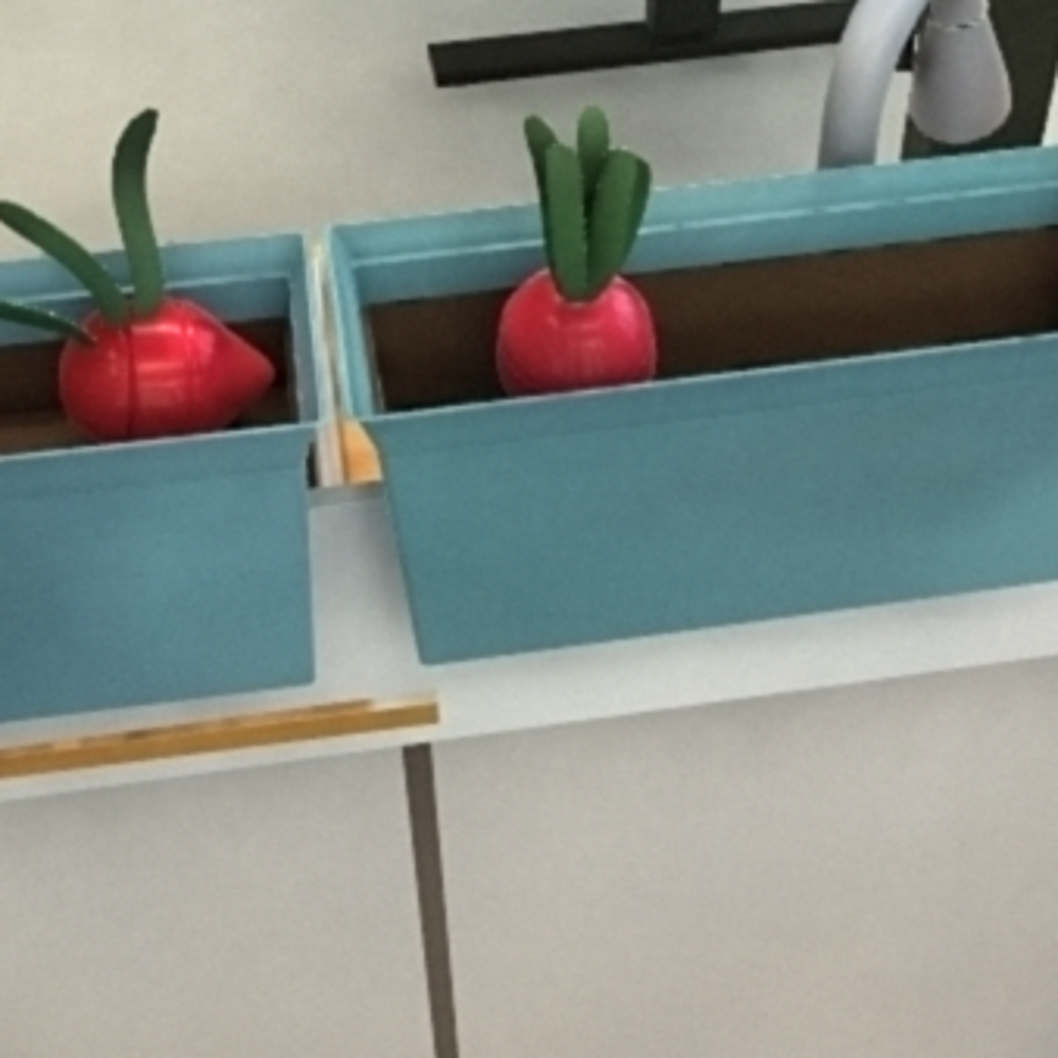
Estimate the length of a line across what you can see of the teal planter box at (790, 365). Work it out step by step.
Real size ~ 14.4 cm
Edges: (767, 178), (821, 611)
Size in the image = sqrt((821 - 767)**2 + (611 - 178)**2) = 436 px
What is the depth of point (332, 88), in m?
2.04
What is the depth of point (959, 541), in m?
0.56
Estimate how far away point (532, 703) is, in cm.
63.7
